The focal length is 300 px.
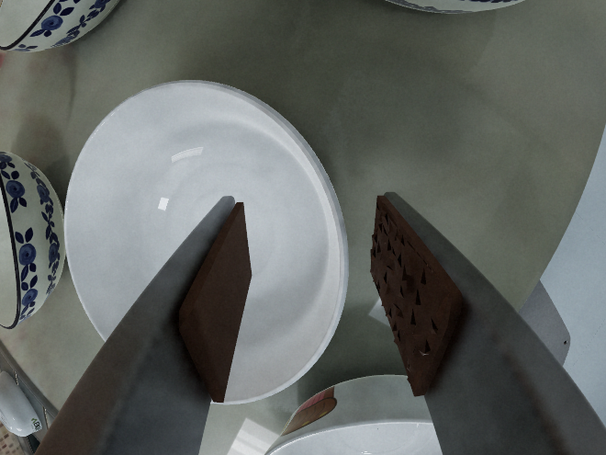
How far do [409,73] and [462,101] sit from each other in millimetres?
32

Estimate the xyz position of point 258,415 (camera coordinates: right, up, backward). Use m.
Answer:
(-0.033, -0.142, -0.191)

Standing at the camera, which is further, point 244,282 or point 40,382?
point 40,382

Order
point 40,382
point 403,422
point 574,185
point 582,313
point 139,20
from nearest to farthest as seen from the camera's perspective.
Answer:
point 403,422, point 574,185, point 139,20, point 40,382, point 582,313

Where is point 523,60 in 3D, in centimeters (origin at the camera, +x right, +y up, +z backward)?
(13.3, 10.1, -12.3)

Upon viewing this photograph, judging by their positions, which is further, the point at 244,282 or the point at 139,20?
the point at 139,20

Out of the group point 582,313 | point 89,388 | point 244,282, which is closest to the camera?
point 89,388

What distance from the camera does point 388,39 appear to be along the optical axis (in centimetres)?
13.8

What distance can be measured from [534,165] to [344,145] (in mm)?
114

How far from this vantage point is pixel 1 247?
19.3 cm

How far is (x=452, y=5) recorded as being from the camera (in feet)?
0.302

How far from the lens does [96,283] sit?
134mm

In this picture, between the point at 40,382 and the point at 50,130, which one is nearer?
the point at 50,130

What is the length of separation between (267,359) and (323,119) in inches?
4.94

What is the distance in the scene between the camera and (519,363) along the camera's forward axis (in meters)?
0.025

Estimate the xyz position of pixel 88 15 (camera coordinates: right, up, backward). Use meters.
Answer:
(-0.151, 0.155, -0.134)

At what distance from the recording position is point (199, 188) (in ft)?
0.538

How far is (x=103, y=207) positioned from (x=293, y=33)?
0.477 ft

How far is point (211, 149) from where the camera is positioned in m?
0.154

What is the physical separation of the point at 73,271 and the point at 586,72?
0.334 meters

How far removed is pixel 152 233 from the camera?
16.9cm

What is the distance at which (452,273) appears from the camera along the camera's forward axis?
4.3 centimetres

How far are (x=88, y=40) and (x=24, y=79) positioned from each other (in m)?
0.124
